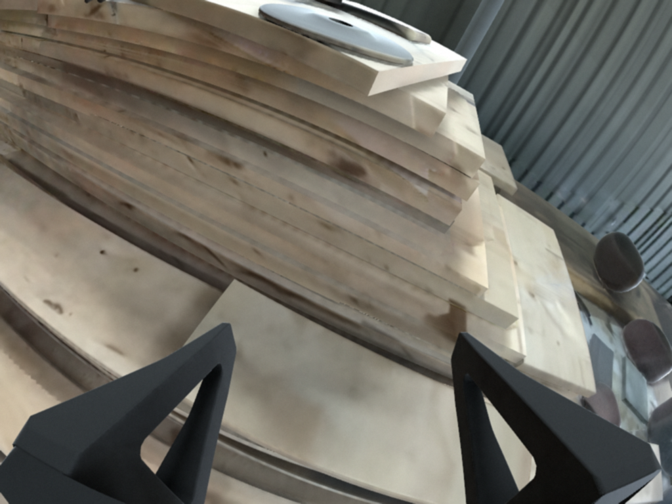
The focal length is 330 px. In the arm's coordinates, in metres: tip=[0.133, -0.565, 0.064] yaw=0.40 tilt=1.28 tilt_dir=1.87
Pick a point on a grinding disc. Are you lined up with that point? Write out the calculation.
Grinding disc: at (318, 21)
Going straight down, the gripper lands at: (276, 420)
Error right in the image: about -0.046 m (measured in the arm's xy plane; from this camera angle, the point appears right of the landing spot)
Error up in the image: about 0.152 m
Image right, in the arm's axes = (cos(yaw), sin(yaw)) = (cos(0.40), sin(0.40)) = (0.921, 0.389)
Image up, in the arm's axes = (-sin(yaw), cos(yaw)) = (-0.389, 0.921)
Move = error right * image right + error up * image up = -0.046 * (0.921, 0.389) + 0.152 * (-0.389, 0.921) = (-0.101, 0.122) m
Target = tip + move = (0.133, -0.565) + (-0.101, 0.122) = (0.032, -0.443) m
Length of the move = sqrt((-0.101)^2 + 0.122^2) = 0.158 m
Lined up (within 0.02 m)? 0.158 >= 0.02, so no
